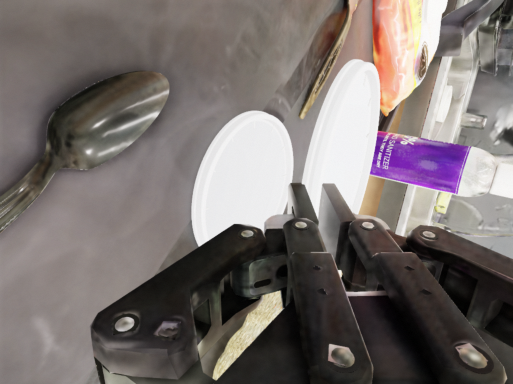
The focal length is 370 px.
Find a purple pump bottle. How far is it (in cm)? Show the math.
Location: (416, 164)
Endpoints: (429, 189), (439, 141)
Size in pixels = √((439 - 429)² + (189 - 141)²) = 49 px
True size ≈ 4.5 cm
Distance from the camera = focal length × true size / size in pixels = 370 × 4.5 / 49 = 34.0 cm
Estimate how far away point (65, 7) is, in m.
0.144
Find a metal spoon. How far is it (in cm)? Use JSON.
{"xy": [97, 127], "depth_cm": 16.5}
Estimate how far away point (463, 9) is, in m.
0.540
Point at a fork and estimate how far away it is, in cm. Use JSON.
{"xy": [305, 109], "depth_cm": 32.3}
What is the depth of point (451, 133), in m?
0.983
